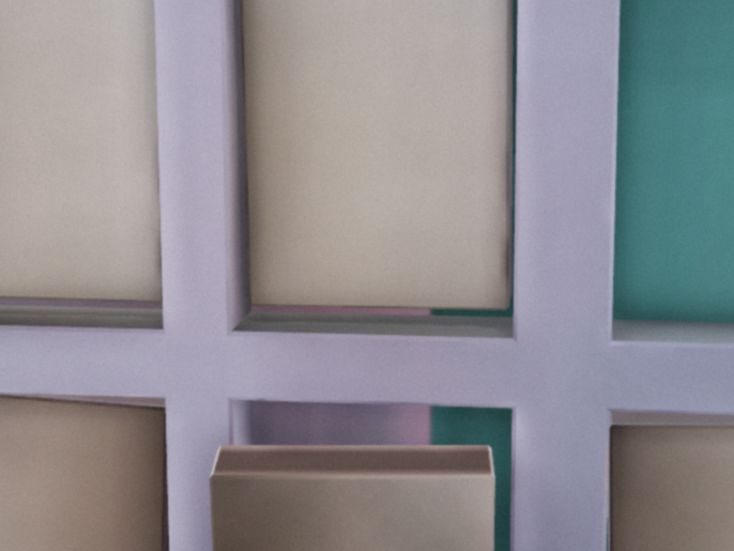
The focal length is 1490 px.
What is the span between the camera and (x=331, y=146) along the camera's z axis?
210mm

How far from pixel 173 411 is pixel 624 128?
0.076 metres

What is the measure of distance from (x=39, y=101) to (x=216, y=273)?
3.6 centimetres

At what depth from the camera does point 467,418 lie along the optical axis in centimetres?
22.4

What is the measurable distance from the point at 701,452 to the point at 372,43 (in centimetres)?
7.3

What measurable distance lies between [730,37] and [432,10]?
42mm

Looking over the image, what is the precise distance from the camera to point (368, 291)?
0.699ft

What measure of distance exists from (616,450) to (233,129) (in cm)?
7.1

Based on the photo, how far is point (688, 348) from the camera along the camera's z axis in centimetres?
20.3

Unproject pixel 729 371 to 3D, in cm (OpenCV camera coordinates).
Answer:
(4.9, 1.3, 20.3)

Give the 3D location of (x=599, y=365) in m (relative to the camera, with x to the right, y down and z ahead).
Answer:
(0.032, 0.012, 0.205)

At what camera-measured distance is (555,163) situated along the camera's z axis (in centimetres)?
20.1

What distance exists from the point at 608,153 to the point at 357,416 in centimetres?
5.7

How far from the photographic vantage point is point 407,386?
209 mm

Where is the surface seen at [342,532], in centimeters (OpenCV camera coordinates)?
(-0.3, 3.4, 19.8)

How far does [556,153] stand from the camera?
0.658 feet

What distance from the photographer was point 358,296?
21.3 cm

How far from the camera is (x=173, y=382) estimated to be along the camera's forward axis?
0.701 ft
